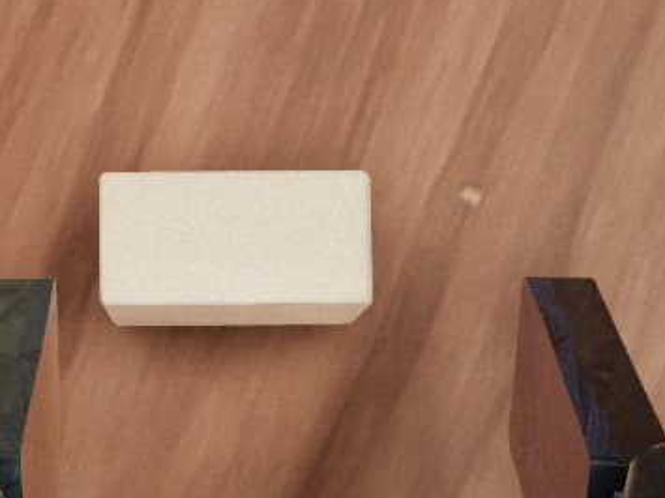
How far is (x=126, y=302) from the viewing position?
0.598ft

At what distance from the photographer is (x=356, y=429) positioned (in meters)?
0.212

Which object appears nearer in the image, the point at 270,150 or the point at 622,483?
the point at 622,483

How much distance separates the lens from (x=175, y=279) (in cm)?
18.3

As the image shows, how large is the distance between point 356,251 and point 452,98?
0.041 metres

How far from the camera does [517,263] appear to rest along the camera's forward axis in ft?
0.710

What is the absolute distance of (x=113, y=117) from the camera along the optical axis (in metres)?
0.215

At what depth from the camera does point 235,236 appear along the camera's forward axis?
184mm

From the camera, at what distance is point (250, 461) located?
0.691ft

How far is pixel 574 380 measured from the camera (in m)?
0.159

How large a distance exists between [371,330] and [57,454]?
0.051 metres

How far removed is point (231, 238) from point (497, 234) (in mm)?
45

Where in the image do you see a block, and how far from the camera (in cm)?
(227, 242), 18.4 cm

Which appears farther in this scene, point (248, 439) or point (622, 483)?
point (248, 439)

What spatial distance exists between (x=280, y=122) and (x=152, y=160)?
0.017 metres

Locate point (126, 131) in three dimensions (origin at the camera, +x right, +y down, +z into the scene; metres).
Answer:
(-0.026, -0.015, 0.215)

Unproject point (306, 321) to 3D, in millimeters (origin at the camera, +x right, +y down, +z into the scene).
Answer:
(-3, 9, 207)
